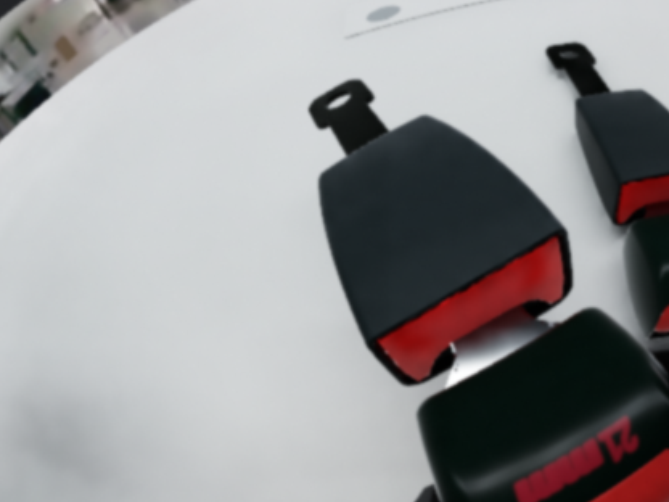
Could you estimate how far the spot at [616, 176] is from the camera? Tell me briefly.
About 13.6cm.
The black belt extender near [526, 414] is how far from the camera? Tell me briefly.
Close to 6.1cm.
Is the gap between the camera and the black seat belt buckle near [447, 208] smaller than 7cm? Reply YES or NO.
NO
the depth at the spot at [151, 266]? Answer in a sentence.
I'd estimate 28.0cm.
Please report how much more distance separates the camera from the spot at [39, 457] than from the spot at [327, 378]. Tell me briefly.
Looks like 4.6cm.
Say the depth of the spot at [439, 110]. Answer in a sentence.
The depth is 24.8cm.
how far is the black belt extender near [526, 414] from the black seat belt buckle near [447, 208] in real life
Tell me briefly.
About 4.7cm.
